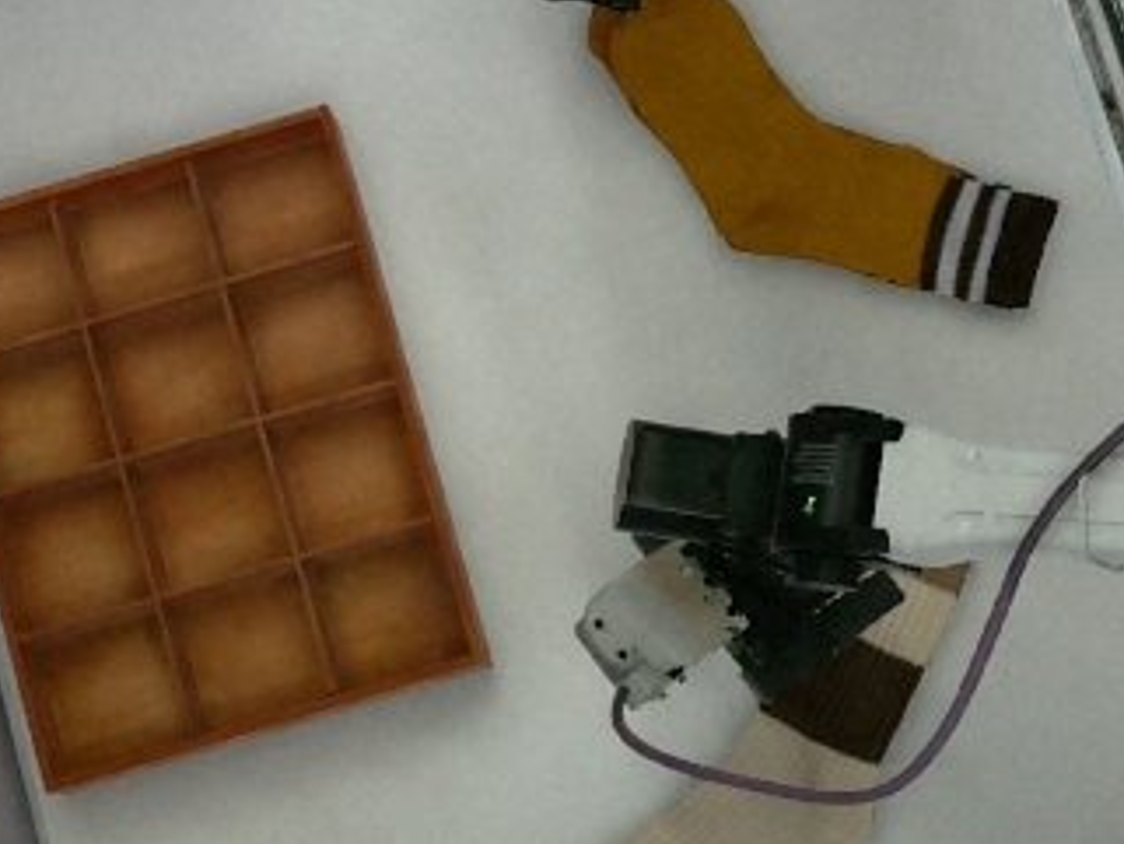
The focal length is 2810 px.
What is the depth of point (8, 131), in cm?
171.0
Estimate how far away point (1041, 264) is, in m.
1.68
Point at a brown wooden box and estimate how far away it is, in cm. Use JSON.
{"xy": [148, 341], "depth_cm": 167.1}
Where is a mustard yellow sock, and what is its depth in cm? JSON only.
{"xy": [782, 183], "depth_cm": 168.3}
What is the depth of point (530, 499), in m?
1.66
